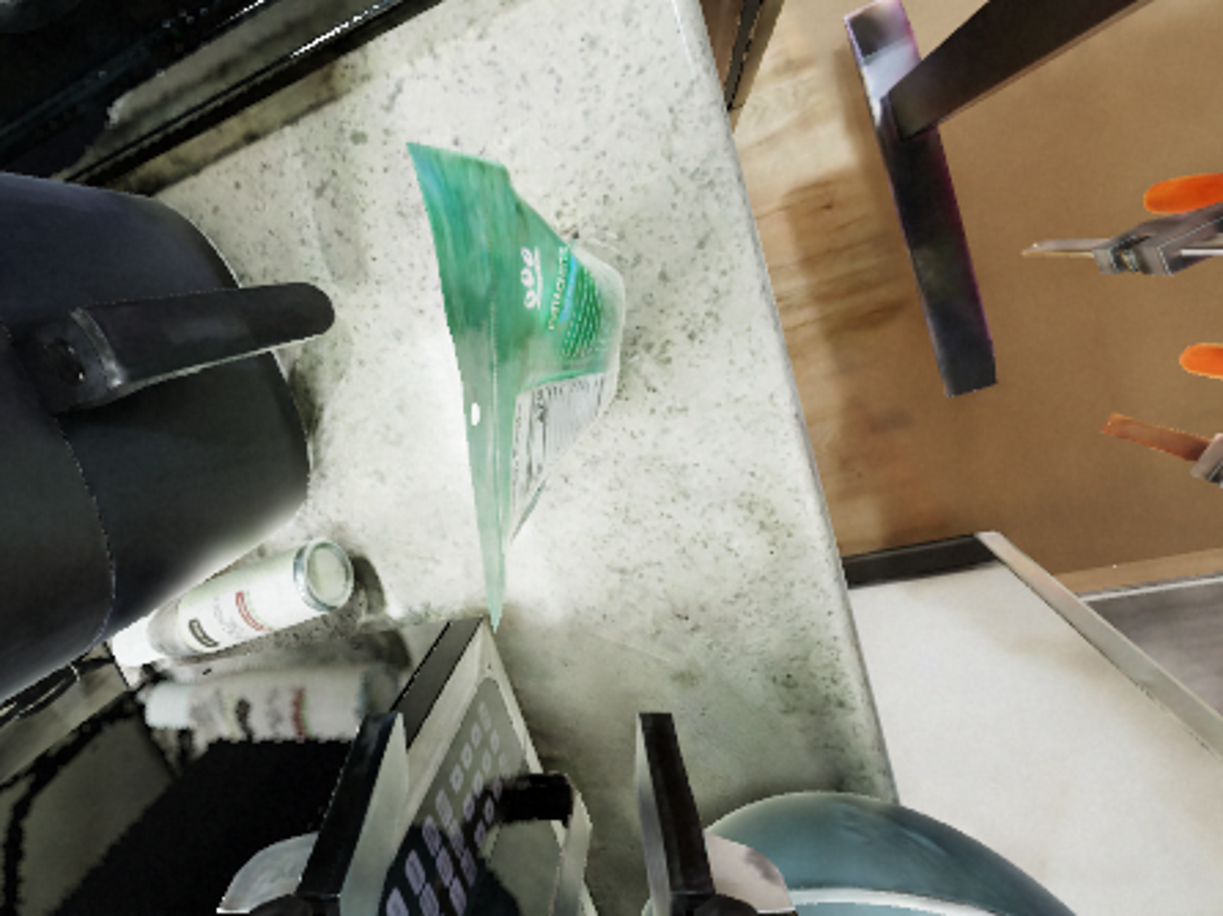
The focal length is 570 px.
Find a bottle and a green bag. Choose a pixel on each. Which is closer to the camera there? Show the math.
Bottle: at (305, 585), depth ≈ 38.1 cm
Green bag: at (527, 289), depth ≈ 20.4 cm
Depths: 20.4 < 38.1
Closer: green bag
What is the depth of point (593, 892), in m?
0.468
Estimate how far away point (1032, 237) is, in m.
1.003
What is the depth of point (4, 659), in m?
0.230
